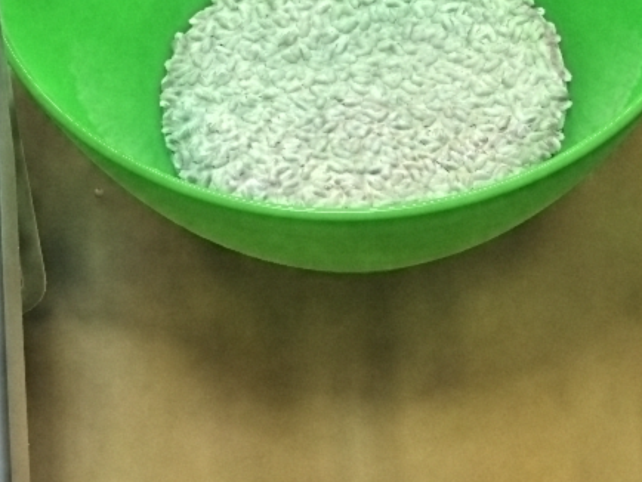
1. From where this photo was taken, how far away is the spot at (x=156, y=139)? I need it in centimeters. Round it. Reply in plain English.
The distance between the camera and the spot at (x=156, y=139) comes out to 101 cm.
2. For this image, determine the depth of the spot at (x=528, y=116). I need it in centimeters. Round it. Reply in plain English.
Along the camera's viewing axis, the spot at (x=528, y=116) is 100 cm out.
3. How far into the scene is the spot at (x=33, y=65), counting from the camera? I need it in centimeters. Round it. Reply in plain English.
In camera coordinates, the spot at (x=33, y=65) has a depth of 96 cm.
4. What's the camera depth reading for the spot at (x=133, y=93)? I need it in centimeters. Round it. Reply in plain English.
Measured from the camera, the spot at (x=133, y=93) is 101 cm away.
